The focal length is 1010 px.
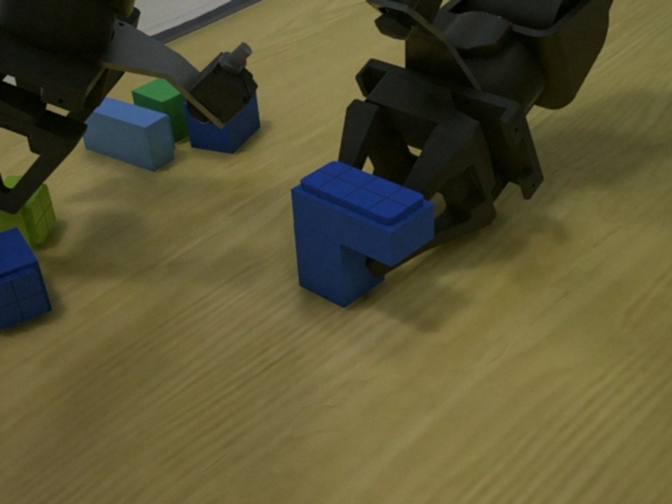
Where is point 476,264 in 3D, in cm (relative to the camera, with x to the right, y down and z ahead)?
(7.4, 0.7, 53.1)

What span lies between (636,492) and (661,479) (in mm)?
13

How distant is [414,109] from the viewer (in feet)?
1.71

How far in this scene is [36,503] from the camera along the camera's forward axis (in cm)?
41.5

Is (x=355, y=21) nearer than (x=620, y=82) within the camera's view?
No

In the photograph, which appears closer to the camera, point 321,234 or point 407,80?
point 321,234

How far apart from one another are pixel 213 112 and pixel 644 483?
0.28 meters

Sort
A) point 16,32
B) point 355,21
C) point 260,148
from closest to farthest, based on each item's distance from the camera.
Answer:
point 16,32 → point 260,148 → point 355,21

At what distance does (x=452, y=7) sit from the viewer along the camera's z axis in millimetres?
564

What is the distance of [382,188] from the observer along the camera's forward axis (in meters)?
0.48

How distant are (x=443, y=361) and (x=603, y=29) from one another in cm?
22.2

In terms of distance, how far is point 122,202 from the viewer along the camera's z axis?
61.1 cm

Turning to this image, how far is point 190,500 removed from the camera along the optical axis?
411 mm

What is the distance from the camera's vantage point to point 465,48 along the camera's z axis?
530mm

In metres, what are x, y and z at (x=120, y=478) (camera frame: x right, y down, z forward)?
(-0.090, 0.095, 0.424)

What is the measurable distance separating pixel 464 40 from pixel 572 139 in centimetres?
13.6

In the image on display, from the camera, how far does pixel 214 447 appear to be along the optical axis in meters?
0.43
